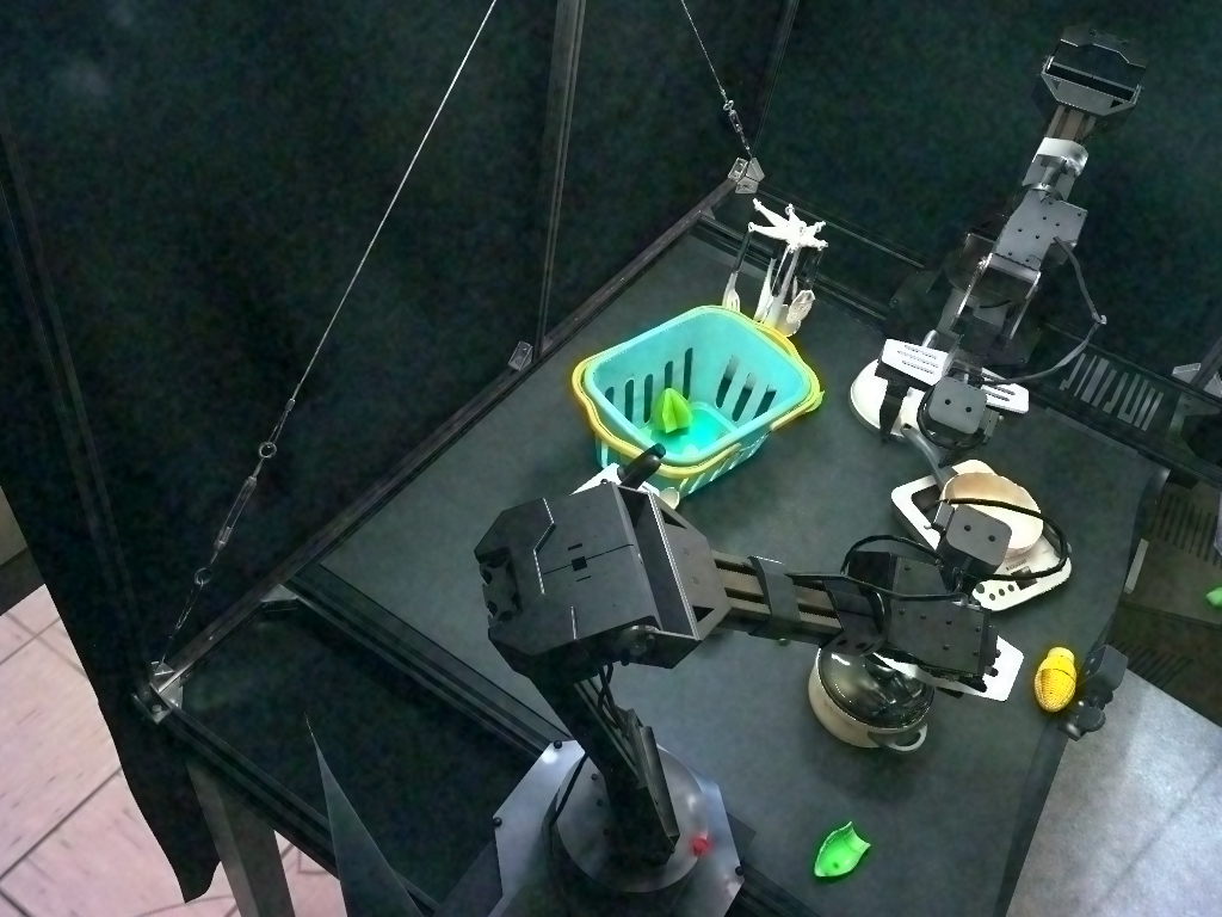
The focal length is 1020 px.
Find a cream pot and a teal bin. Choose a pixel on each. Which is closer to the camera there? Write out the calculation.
Cream pot: pixel (883, 738), depth ~ 96.1 cm
Teal bin: pixel (772, 354), depth ~ 119.6 cm
Depths: 96.1 < 119.6
Answer: cream pot
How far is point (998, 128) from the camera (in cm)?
145.7
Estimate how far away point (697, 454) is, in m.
1.058
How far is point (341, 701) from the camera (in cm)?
95.8
